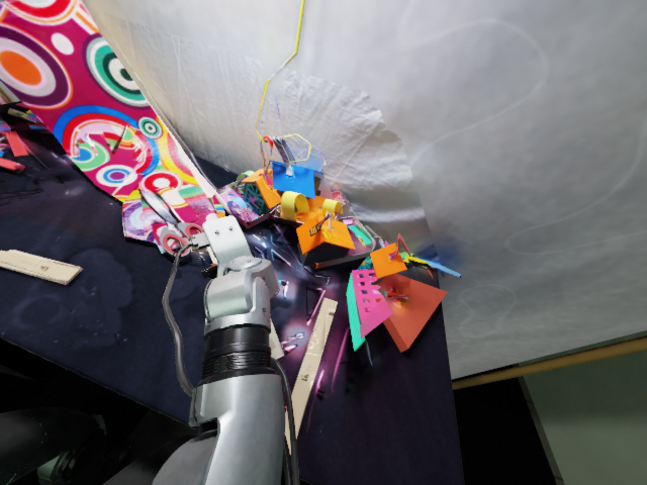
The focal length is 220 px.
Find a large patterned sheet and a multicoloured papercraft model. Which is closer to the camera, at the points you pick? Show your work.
Large patterned sheet: pixel (94, 133), depth ≈ 52.9 cm
Multicoloured papercraft model: pixel (240, 194), depth ≈ 58.2 cm
Depths: 52.9 < 58.2
Closer to the camera: large patterned sheet
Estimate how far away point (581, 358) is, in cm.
67.8
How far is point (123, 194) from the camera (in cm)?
49.5
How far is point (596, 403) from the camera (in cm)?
100.7
